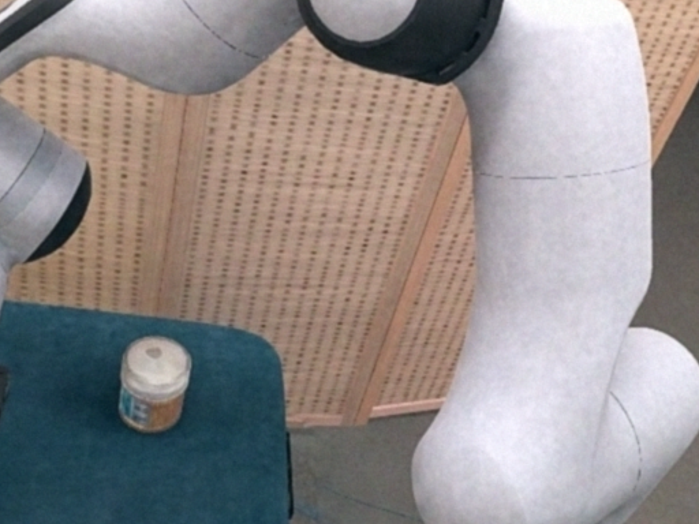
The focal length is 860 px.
From the viewpoint of this photo, the surface at x=52, y=265 is 153.3 cm away.
From where the picture was taken, the surface at x=515, y=319 is about 53.0 cm away.
Seen from the camera, the surface at x=634, y=199 lies at a depth of 51.3 cm.
